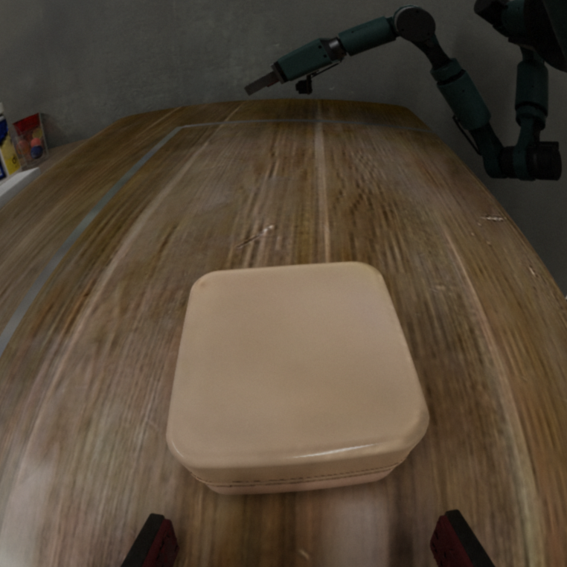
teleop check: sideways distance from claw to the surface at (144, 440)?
Left: 8.0 centimetres
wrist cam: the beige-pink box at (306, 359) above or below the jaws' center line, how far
Up: 5.2 centimetres
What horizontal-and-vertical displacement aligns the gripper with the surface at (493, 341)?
Right: 12.7 centimetres and up: 4.0 centimetres
